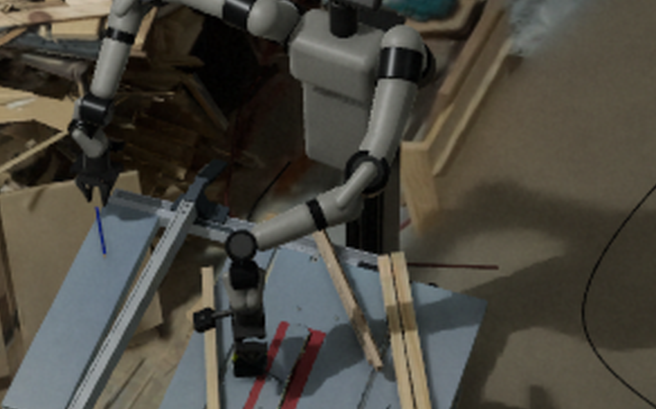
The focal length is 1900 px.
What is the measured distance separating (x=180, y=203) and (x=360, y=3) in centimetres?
65.9

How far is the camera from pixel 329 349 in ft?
12.969

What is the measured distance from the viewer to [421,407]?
383.5cm

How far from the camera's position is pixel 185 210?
412.2 cm

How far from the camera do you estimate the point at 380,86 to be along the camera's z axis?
3747 mm

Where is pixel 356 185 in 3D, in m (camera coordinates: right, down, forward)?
(0.054, -0.037, 3.688)

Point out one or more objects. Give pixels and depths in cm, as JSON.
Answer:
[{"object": "aluminium rip fence", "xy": [160, 259], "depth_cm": 404.2}, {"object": "blade insert", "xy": [293, 344], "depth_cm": 396.1}, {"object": "grey side table extension", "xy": [61, 347], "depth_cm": 396.8}]

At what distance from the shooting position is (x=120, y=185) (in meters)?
4.708

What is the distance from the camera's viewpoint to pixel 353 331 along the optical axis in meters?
3.980

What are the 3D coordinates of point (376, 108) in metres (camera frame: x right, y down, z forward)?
(0.094, -0.186, 3.742)

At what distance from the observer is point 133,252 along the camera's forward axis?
13.513ft

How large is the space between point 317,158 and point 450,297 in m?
0.438

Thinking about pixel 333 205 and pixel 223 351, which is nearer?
pixel 333 205

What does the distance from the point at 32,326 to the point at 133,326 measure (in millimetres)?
974

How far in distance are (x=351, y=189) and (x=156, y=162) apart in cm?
143.4

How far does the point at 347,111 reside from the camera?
4014 mm

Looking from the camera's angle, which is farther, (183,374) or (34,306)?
(34,306)

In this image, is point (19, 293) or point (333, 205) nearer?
point (333, 205)
